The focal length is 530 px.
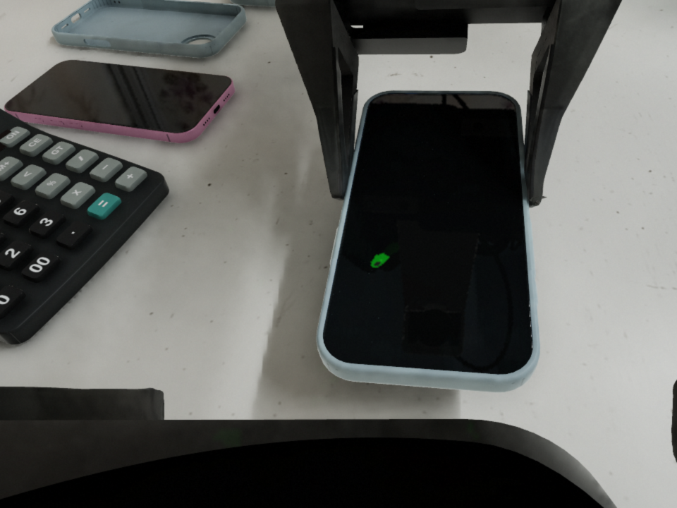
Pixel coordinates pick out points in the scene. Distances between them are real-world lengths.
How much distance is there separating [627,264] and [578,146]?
0.093 m

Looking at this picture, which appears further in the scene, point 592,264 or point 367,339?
point 592,264

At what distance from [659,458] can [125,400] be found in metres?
0.187

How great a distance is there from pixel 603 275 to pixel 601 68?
0.193 m

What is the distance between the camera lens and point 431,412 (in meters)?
0.205

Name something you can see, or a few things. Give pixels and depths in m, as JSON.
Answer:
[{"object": "black phone", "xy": [457, 224], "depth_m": 0.203}, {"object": "phone case", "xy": [434, 378], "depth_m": 0.166}, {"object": "black calculator", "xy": [2, 279], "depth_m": 0.257}]

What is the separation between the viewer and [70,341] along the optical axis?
247 millimetres

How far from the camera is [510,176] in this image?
0.215 meters

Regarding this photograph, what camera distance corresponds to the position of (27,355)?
0.802 ft

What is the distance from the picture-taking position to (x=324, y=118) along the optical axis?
0.681ft

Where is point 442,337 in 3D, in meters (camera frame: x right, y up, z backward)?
(0.035, -0.028, -0.174)

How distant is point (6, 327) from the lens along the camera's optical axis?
0.793ft

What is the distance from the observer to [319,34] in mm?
197

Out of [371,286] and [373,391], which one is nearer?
[371,286]

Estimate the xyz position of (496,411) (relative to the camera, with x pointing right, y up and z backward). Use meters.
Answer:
(0.062, -0.062, -0.203)

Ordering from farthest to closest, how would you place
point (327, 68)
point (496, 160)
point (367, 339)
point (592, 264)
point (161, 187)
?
point (161, 187)
point (592, 264)
point (496, 160)
point (327, 68)
point (367, 339)

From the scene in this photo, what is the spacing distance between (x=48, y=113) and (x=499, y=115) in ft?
0.975

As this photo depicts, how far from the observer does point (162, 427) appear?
0.018m
